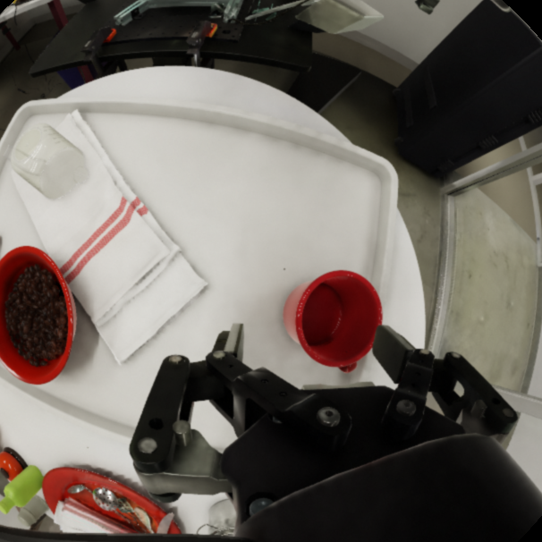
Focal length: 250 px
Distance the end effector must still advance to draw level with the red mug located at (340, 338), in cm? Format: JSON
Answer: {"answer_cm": 10.9}
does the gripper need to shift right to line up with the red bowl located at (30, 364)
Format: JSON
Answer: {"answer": false}
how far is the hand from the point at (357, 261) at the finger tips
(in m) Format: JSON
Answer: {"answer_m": 0.188}
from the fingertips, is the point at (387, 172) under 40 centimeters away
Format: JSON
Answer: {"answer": true}
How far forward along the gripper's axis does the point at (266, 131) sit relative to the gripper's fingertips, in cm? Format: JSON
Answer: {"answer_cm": 18.4}
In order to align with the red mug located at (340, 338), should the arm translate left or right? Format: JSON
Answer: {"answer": "right"}
